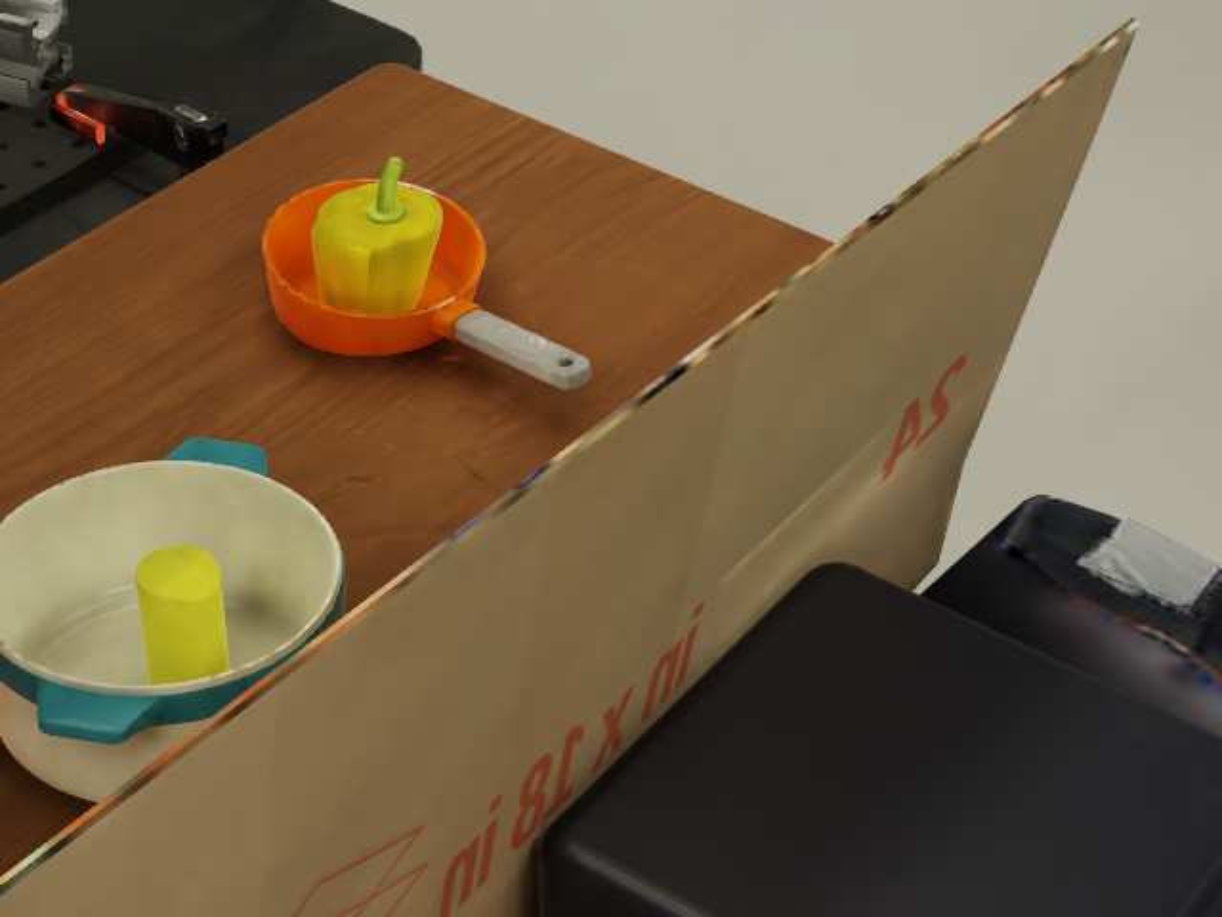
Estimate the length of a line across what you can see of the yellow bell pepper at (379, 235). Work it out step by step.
True size ≈ 4.6 cm
Edges: (317, 217), (433, 252)
Size in pixels = √((433 − 317)² + (252 − 217)²) = 121 px
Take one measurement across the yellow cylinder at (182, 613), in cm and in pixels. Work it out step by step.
True size ≈ 2.7 cm
Edges: (139, 618), (223, 609)
Size in pixels = √((223 − 139)² + (618 − 609)²) = 84 px
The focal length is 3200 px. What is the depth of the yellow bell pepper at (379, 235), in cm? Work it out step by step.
Distance = focal length × true size ÷ size in pixels = 3200 × 4.6 ÷ 121 = 121.7 cm
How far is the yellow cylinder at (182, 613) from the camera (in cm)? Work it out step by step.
Distance = focal length × true size ÷ size in pixels = 3200 × 2.7 ÷ 84 = 102.9 cm
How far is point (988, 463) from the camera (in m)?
2.225
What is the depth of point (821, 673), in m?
1.128
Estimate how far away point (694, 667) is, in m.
1.124
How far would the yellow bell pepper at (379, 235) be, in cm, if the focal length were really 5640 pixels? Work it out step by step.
Distance = focal length × true size ÷ size in pixels = 5640 × 4.6 ÷ 121 = 214.4 cm
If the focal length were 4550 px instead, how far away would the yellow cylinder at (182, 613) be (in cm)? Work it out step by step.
Distance = focal length × true size ÷ size in pixels = 4550 × 2.7 ÷ 84 = 146.2 cm
